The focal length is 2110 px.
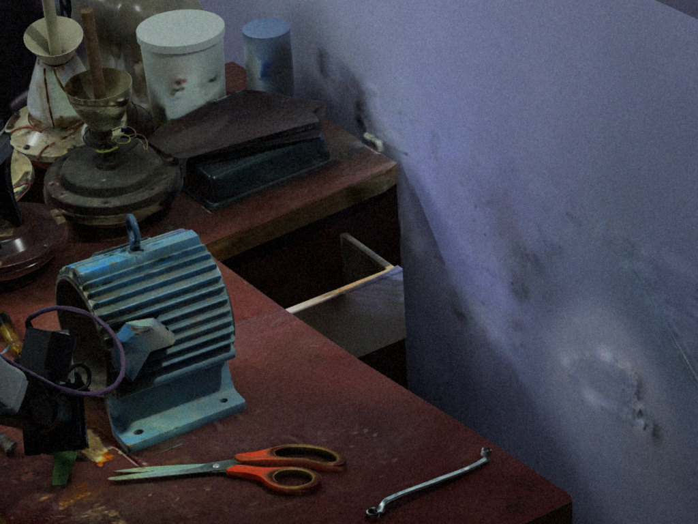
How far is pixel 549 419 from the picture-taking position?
3.372 m

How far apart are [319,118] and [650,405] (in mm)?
766

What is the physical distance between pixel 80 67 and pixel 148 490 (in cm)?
93.8

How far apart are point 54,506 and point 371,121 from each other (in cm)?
104.5

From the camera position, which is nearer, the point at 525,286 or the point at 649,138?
the point at 649,138

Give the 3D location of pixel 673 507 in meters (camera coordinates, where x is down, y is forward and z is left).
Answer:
(0.367, 3.159, -0.485)

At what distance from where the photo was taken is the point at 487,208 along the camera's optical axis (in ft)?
10.884

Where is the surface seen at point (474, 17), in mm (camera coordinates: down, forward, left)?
(-366, 3166, -188)

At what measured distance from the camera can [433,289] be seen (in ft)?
11.635

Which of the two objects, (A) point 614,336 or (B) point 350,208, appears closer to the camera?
(A) point 614,336

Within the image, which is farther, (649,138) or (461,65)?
(461,65)

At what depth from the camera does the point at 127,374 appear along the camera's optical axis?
2.749 metres

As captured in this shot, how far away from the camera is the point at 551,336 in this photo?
328.5 centimetres

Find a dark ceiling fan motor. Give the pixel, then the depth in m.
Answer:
[90, 191], 3.312 m

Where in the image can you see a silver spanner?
(373, 511)

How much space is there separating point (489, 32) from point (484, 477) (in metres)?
0.740

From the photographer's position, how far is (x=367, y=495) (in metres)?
2.730

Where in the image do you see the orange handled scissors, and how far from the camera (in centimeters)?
(250, 464), 279.1 centimeters

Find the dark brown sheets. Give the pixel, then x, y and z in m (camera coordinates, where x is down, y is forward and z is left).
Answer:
[250, 117], at (-0.236, 3.459, 0.161)

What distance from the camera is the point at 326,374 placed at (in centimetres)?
297.7

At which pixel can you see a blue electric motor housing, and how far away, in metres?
[165, 366], 2.841 metres

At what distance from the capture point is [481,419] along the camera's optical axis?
3.556m
